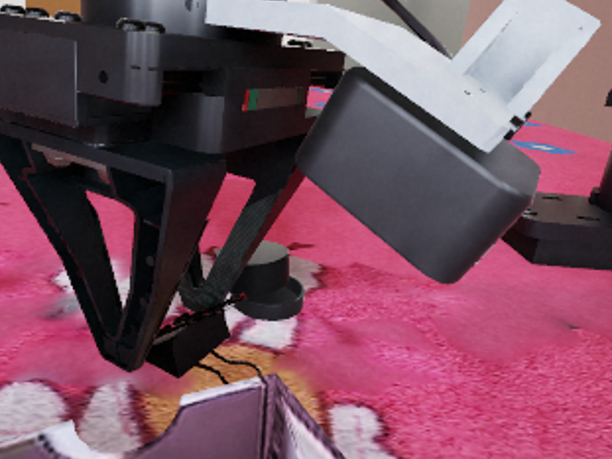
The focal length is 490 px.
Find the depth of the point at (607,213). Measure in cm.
32.0
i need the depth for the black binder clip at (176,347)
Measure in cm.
15.9
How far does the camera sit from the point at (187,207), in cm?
11.3
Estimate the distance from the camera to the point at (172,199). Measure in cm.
10.4
